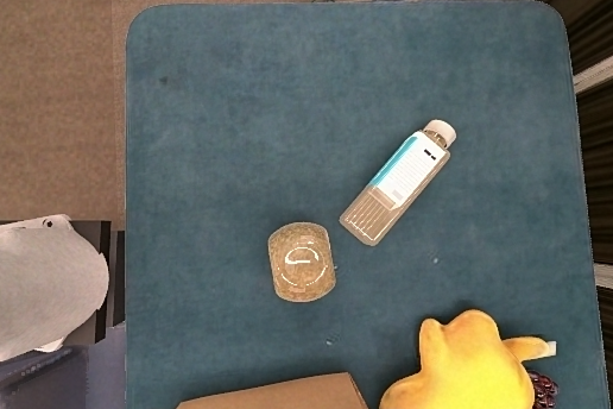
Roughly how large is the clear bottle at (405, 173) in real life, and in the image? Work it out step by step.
Physical size ~ 18.7 cm
Opposite edges: (354, 235), (440, 134)
Size in the image = sqrt((440 - 354)**2 + (235 - 134)**2) = 133 px
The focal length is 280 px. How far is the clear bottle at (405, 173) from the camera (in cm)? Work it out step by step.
Distance from the camera = focal length * physical size / size in the image = 280 * 18.7 / 133 = 39.4 cm
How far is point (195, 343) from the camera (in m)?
0.410
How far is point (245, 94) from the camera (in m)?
0.440
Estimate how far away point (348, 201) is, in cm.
43.0
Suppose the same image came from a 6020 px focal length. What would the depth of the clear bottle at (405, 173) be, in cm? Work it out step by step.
Distance from the camera = focal length * physical size / size in the image = 6020 * 18.7 / 133 = 846.4 cm
